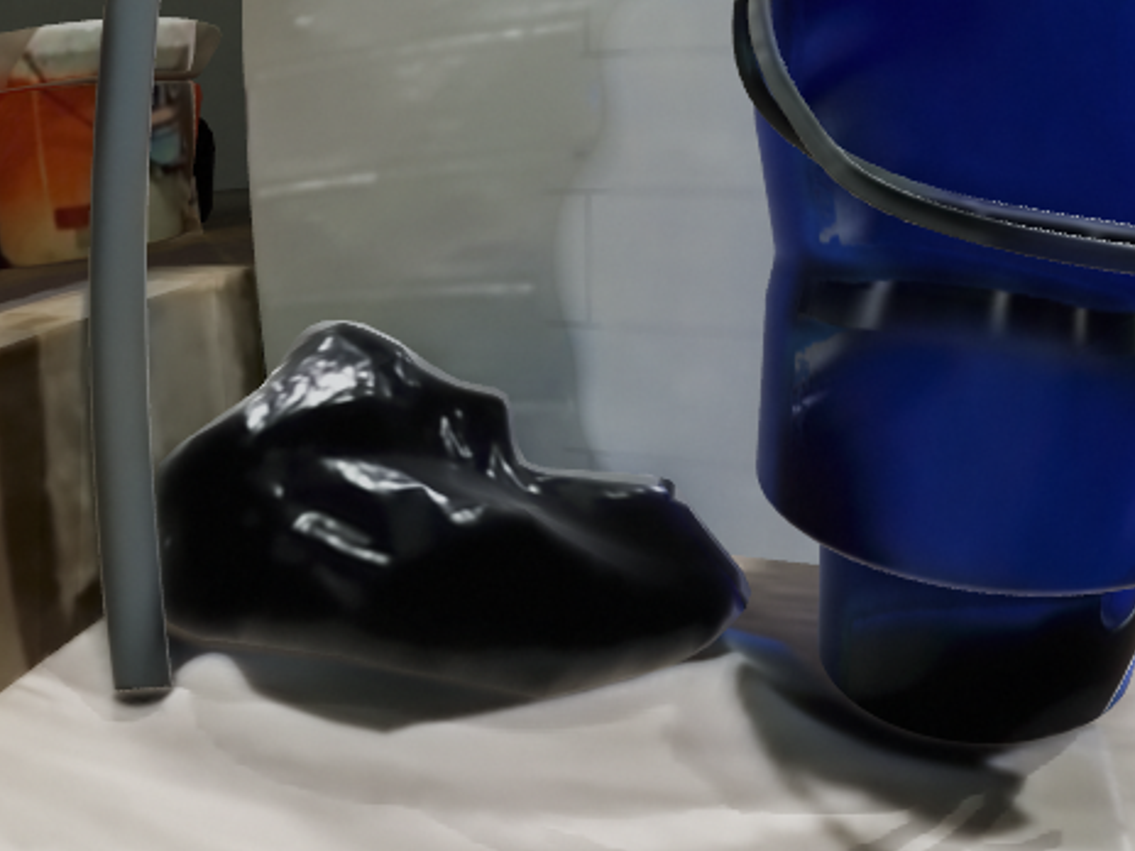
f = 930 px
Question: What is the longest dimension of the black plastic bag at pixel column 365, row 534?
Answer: 10.9 in

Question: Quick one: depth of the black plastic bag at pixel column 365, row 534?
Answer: 15.1 in

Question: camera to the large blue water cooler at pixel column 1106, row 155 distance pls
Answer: 9.8 in

